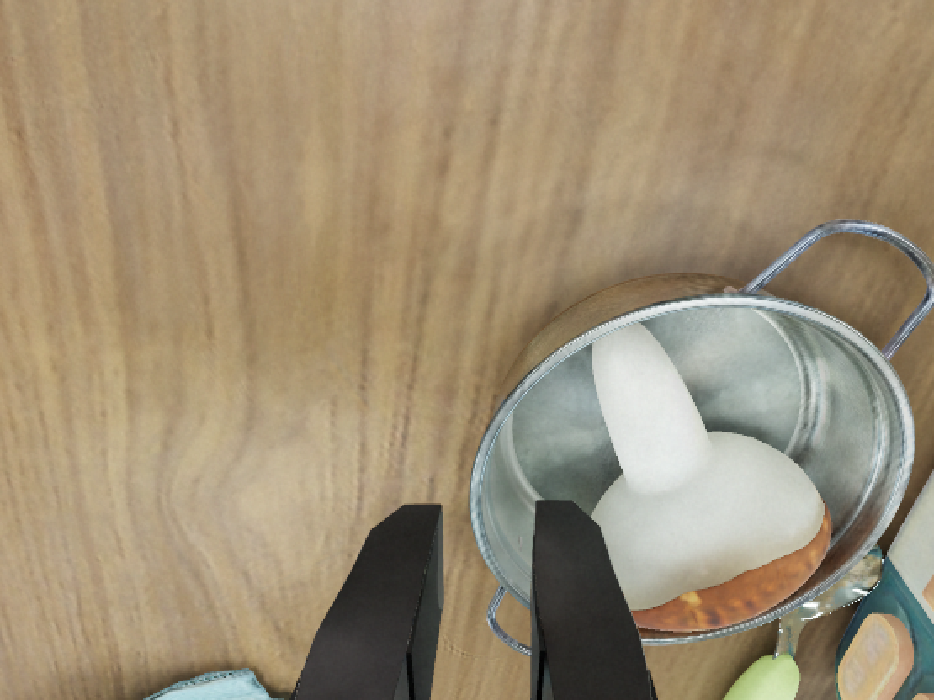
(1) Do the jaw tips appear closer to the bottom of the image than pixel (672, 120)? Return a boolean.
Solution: true
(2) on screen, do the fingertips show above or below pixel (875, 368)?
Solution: below
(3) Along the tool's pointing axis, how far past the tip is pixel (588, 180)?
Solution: 51 mm
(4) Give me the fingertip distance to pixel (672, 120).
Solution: 101 mm
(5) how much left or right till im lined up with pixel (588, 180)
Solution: right 22 mm
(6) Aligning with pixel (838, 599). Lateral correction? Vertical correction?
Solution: right 113 mm / down 68 mm
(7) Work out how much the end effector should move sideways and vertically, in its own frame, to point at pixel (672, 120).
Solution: right 40 mm / up 78 mm
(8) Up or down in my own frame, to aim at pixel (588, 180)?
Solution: up
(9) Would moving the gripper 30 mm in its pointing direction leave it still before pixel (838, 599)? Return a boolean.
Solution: true
